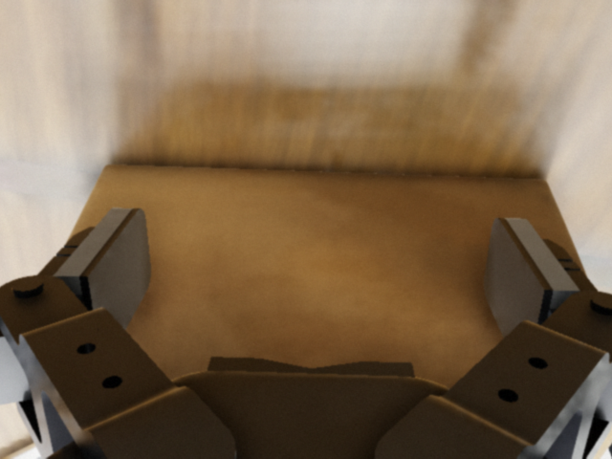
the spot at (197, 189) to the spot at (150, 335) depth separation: 4.4cm
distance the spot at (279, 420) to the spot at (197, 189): 12.9cm
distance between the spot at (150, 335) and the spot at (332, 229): 6.2cm
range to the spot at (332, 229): 18.3cm
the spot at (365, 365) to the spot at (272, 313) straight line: 7.1cm
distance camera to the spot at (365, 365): 9.1cm
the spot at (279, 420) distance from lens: 7.9cm
